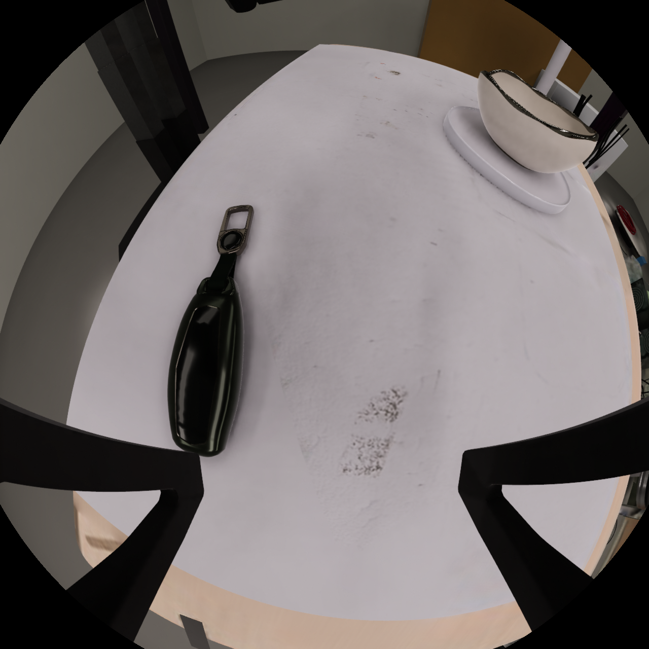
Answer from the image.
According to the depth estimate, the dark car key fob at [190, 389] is 4.4 in from the camera.
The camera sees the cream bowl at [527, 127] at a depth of 4.6 in.
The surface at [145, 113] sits 13.4 in from the camera.
